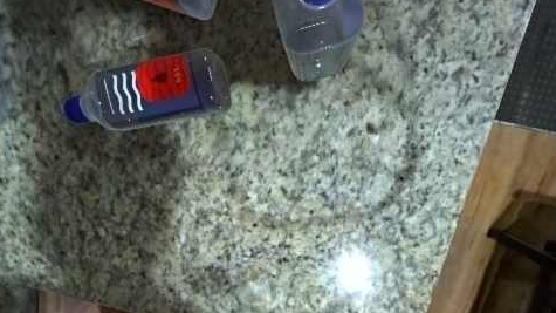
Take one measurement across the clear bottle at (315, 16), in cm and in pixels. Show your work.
Physical span ≈ 6.0 cm
Endpoints: (277, 24), (365, 8)
Apparent span = √((365 − 277)² + (24 − 8)²) = 89 px
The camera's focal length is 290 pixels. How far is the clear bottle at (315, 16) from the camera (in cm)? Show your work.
Distance from the camera = focal length × physical span / apparent span = 290 × 6.0 / 89 = 19.6 cm
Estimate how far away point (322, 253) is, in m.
0.378
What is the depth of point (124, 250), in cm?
40.2
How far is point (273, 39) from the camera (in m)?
0.332
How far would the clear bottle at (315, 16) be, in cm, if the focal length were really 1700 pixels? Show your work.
Distance from the camera = focal length × physical span / apparent span = 1700 × 6.0 / 89 = 114.6 cm
